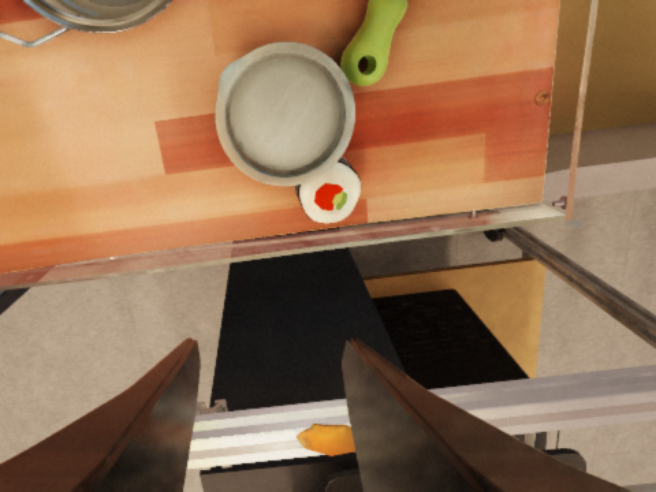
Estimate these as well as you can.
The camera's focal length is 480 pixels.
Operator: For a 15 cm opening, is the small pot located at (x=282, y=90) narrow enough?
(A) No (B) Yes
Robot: (B)
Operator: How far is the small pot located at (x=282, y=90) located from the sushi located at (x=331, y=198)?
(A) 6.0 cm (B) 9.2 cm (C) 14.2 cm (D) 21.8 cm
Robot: (A)
